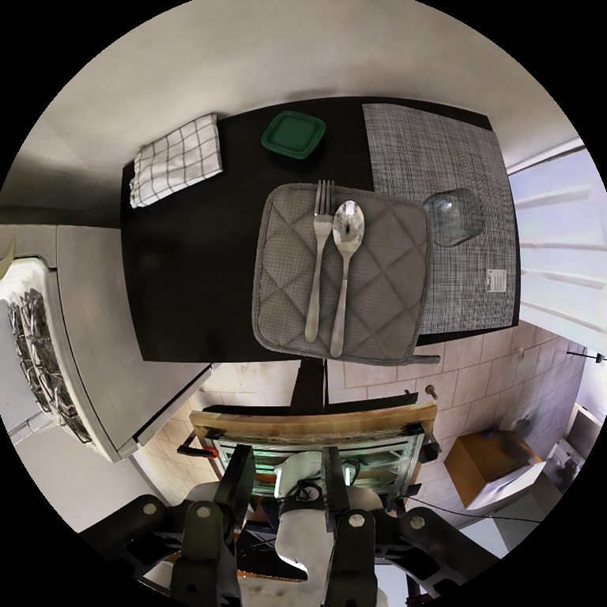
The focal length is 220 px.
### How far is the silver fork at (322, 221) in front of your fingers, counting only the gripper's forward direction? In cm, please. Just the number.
16.3

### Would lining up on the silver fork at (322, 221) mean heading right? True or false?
true

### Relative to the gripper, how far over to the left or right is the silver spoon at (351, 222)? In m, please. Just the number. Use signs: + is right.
+0.060

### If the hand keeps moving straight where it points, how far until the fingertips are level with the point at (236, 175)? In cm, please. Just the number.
28.5

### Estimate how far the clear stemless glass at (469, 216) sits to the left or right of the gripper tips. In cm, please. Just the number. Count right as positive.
+27.5

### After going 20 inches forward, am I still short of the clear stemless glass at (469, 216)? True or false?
false

